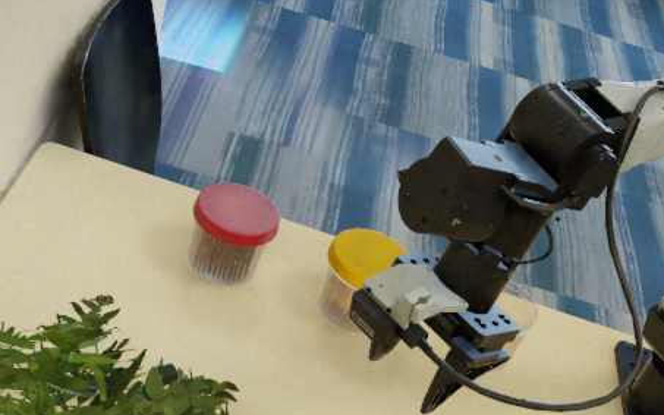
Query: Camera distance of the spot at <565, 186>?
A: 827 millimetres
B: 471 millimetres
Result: A
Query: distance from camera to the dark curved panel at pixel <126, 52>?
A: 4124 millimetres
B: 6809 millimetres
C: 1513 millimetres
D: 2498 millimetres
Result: C
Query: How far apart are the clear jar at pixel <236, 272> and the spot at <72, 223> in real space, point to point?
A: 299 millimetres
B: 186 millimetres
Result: B
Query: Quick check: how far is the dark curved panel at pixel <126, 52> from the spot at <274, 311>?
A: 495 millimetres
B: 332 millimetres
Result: A
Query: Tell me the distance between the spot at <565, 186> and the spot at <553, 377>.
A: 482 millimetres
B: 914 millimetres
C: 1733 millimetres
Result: A
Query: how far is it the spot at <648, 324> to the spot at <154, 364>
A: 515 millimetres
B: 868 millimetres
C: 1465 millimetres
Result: A
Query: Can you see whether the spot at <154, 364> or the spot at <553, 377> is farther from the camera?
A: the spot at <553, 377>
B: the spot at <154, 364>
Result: A
